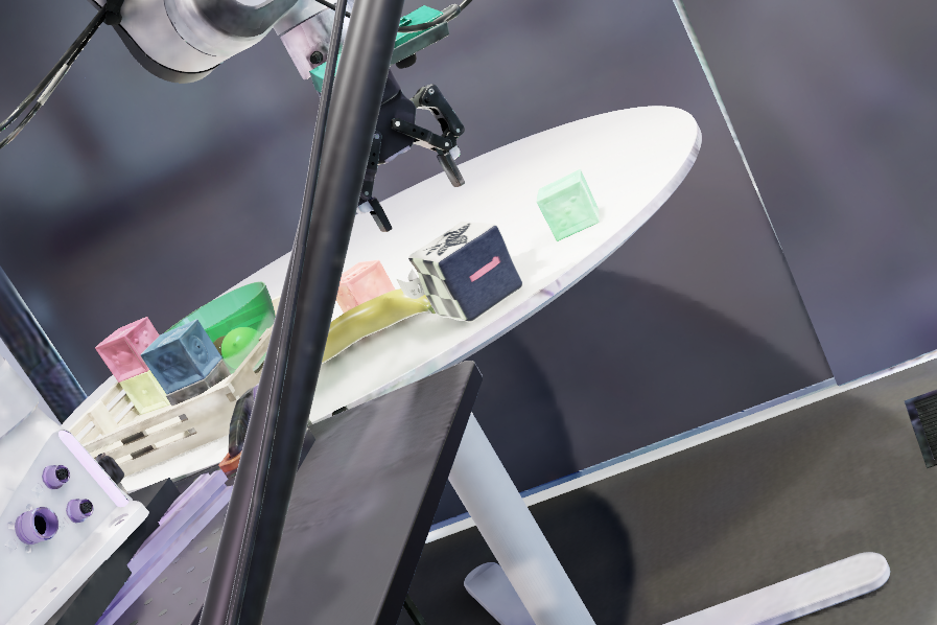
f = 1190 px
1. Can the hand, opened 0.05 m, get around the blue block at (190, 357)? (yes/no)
no
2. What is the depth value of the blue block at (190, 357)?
~1.30 m
